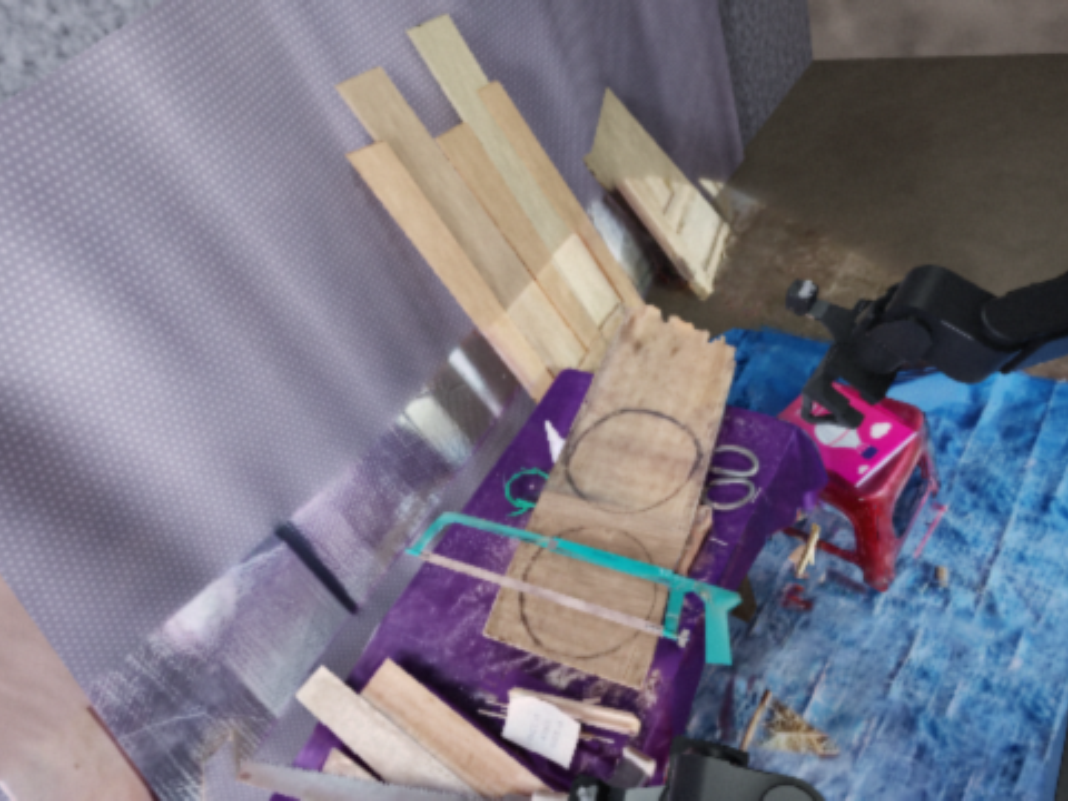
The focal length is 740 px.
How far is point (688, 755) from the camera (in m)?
0.530
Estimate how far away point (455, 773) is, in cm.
93.9
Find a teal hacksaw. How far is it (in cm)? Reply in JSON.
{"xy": [717, 648], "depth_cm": 90.7}
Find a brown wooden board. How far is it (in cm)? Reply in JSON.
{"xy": [659, 377], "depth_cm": 120.2}
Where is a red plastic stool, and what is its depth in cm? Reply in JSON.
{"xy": [877, 503], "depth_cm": 134.6}
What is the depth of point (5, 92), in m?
1.018
